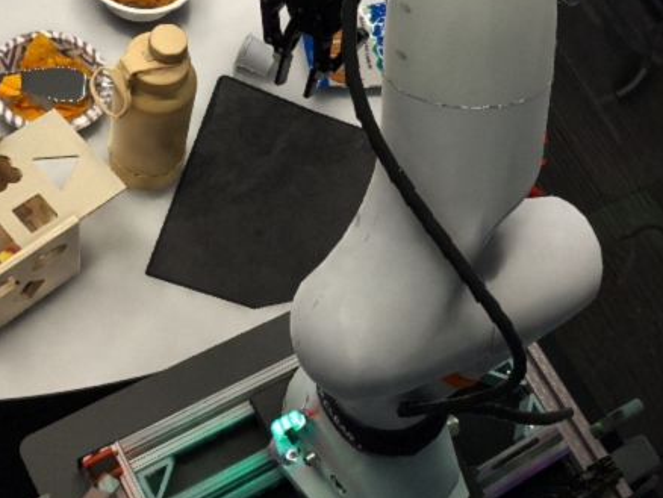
Which one is closer up, the wooden shape sorter box at pixel <3, 215> or the spot at pixel <566, 221>?
[a] the wooden shape sorter box at pixel <3, 215>
[b] the spot at pixel <566, 221>
Answer: b
Which is closer to the camera if you compare the spot at pixel <71, 483> and the spatula at pixel <58, 90>?
[a] the spot at pixel <71, 483>
[b] the spatula at pixel <58, 90>
Answer: a
Give me the depth of the tan water bottle at pixel <136, 147>.
[a] 1154 millimetres
[b] 626 millimetres
[c] 340 millimetres
Answer: a
What distance separates the spot at pixel <247, 426> from the camera?
[a] 1060 millimetres
[b] 522 millimetres
[c] 1509 millimetres
[d] 744 millimetres
Answer: a
Which lies at a shorter distance from the camera: the spot at pixel <383, 108> or the spot at pixel <569, 177>?
[a] the spot at pixel <383, 108>
[b] the spot at pixel <569, 177>
Answer: a
